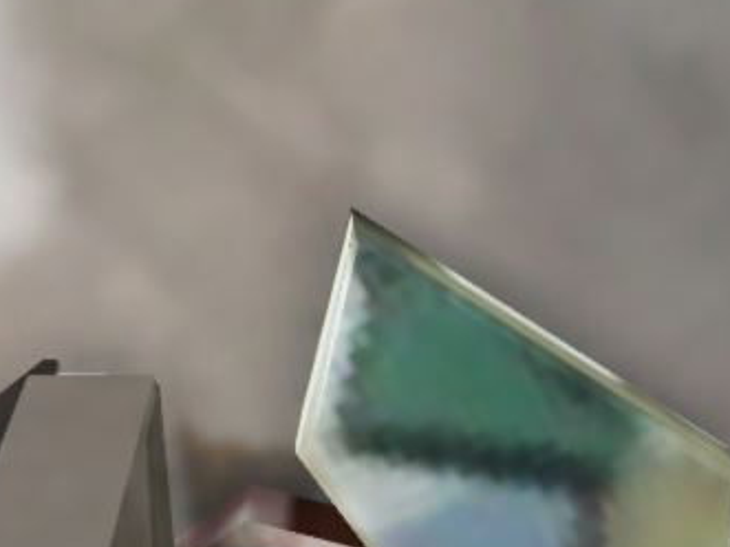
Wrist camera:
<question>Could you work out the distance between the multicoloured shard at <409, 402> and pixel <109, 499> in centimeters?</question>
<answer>2.1 cm</answer>
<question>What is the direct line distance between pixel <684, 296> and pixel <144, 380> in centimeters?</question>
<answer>2.9 cm</answer>
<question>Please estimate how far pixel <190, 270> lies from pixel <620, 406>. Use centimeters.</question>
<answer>2.4 cm</answer>
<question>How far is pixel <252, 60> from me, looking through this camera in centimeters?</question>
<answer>7.6 cm</answer>
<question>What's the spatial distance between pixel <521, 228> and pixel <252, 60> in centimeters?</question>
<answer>1.6 cm</answer>
